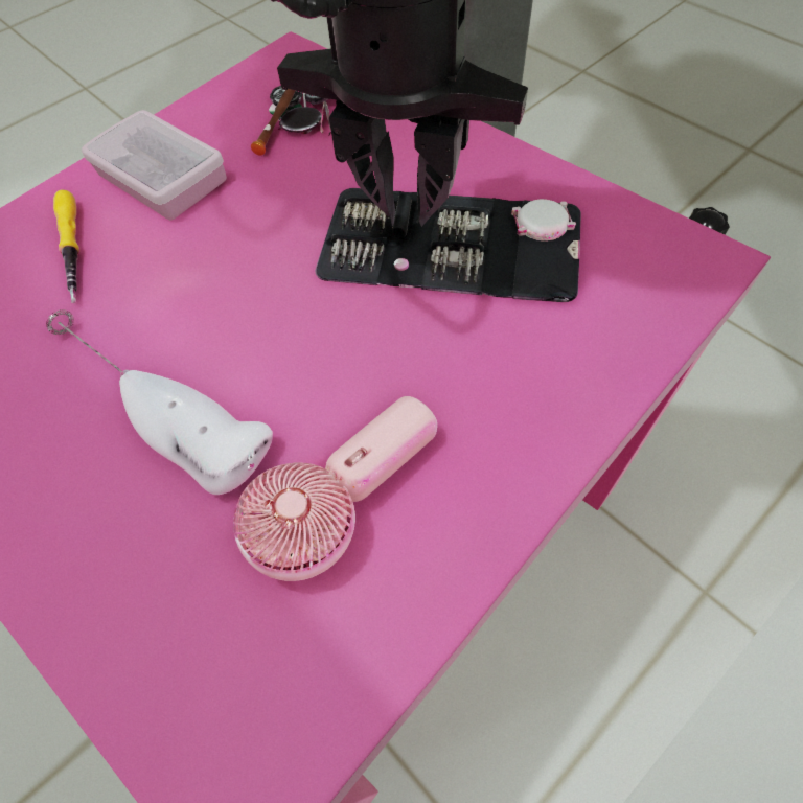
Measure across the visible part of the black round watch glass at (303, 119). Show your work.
True size ≈ 4.0 cm
Endpoints: (280, 119), (320, 119)
Apparent size = 320 − 280 = 40 px
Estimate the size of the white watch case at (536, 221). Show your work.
True size ≈ 4.5 cm
Endpoints: (517, 227), (568, 212)
Apparent size = √((568 − 517)² + (227 − 212)²) = 53 px
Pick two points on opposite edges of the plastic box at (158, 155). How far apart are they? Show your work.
True size ≈ 7.7 cm
Endpoints: (132, 196), (177, 127)
Apparent size = √((177 − 132)² + (196 − 127)²) = 82 px
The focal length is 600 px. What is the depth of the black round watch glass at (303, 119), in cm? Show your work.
Distance from the camera = focal length × true size / apparent size = 600 × 4.0 / 40 = 60.0 cm
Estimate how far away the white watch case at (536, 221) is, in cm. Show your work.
Distance from the camera = focal length × true size / apparent size = 600 × 4.5 / 53 = 50.9 cm
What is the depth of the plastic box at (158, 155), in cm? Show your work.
Distance from the camera = focal length × true size / apparent size = 600 × 7.7 / 82 = 56.3 cm
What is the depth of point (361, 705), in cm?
32.4
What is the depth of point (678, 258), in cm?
47.7
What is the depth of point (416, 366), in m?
0.435
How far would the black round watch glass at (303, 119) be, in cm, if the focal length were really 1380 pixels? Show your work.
Distance from the camera = focal length × true size / apparent size = 1380 × 4.0 / 40 = 138.0 cm
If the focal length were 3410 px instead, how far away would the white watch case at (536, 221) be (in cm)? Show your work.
Distance from the camera = focal length × true size / apparent size = 3410 × 4.5 / 53 = 289.5 cm
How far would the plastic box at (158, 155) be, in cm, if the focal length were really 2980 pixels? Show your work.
Distance from the camera = focal length × true size / apparent size = 2980 × 7.7 / 82 = 279.8 cm
